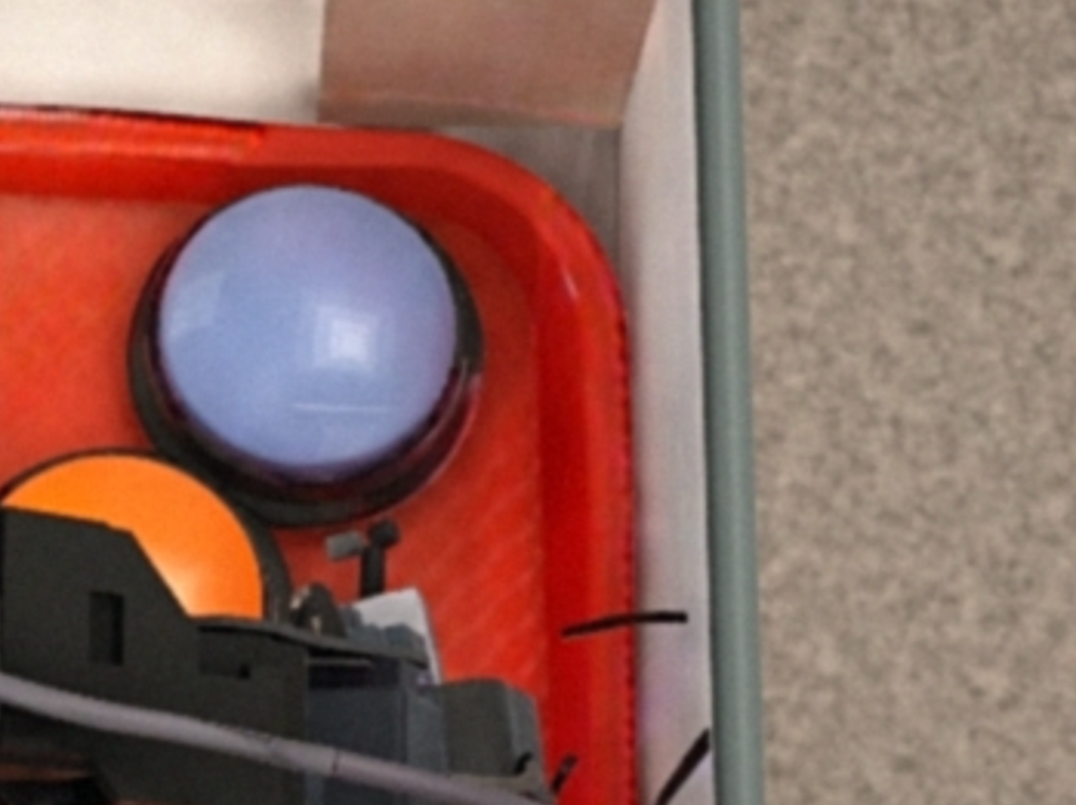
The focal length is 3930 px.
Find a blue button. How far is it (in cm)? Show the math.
Pixel: (282, 325)
Opposite edges: (160, 253), (456, 450)
Size in pixels = sqrt((456 - 160)**2 + (450 - 253)**2) = 356 px
Actual size ~ 8.6 cm
Distance from the camera = focal length * actual size / size in pixels = 3930 * 8.6 / 356 = 94.9 cm
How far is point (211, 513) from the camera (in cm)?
92.7
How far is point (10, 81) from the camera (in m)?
1.000
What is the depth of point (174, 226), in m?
0.984
